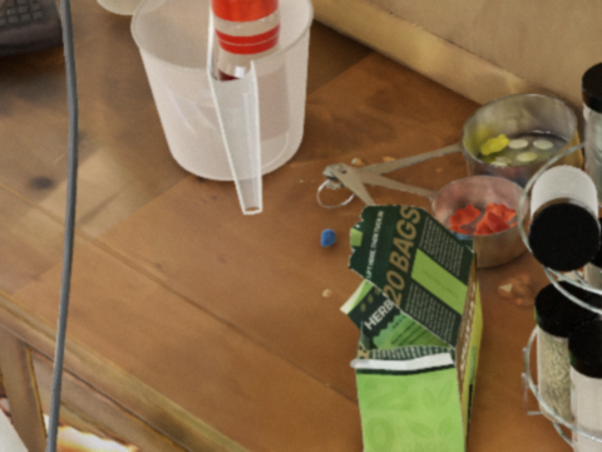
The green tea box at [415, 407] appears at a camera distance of 1.75 meters.
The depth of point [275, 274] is 1.95 meters.
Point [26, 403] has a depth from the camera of 2.13 meters.
